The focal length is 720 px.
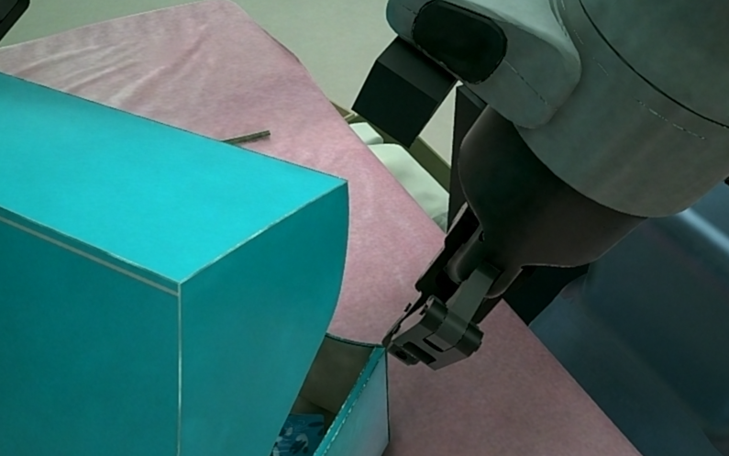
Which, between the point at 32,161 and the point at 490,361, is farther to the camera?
the point at 490,361

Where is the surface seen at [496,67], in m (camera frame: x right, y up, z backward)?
(0.043, 0.052, -0.229)

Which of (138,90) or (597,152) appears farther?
(138,90)

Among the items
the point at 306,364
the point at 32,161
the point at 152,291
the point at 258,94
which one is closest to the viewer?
the point at 152,291

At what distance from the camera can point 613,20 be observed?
19.8 cm

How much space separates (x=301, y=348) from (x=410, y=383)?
0.808 feet

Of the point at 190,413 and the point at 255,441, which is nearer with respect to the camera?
the point at 190,413

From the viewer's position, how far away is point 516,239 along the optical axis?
0.878 ft

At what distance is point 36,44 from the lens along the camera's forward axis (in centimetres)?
90.9

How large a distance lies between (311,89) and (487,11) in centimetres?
60.6

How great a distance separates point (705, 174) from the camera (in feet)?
0.721

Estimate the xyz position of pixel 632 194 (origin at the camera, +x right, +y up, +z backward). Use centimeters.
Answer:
(8.6, 1.1, -22.7)

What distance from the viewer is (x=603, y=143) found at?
0.216 m

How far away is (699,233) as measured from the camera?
1.951 ft

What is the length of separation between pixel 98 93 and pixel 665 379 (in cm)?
67.0

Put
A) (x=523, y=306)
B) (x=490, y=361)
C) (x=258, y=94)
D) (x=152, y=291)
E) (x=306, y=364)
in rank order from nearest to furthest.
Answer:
(x=152, y=291)
(x=306, y=364)
(x=490, y=361)
(x=258, y=94)
(x=523, y=306)

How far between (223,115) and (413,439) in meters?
0.434

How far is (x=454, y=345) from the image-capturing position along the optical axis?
0.923ft

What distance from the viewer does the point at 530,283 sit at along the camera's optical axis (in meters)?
0.868

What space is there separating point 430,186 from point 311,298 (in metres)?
0.891

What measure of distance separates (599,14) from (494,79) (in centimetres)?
4.0

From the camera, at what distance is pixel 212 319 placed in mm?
221

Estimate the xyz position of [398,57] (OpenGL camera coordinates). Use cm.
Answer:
(1.1, 5.7, -23.8)
